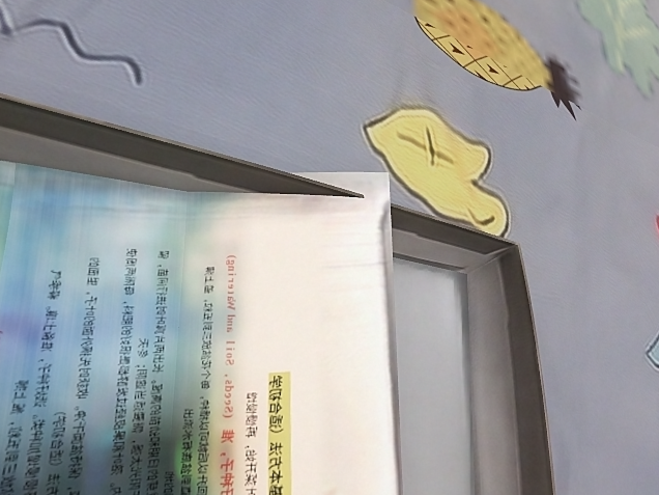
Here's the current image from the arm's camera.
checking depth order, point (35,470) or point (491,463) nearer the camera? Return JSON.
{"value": "point (35,470)"}

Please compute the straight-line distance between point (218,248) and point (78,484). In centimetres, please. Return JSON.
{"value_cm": 8.1}

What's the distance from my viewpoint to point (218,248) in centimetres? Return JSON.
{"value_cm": 13.6}

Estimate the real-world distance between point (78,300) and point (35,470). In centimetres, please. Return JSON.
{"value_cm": 5.0}

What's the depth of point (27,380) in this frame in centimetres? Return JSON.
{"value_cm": 11.3}

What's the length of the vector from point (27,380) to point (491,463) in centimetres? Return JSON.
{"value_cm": 16.9}

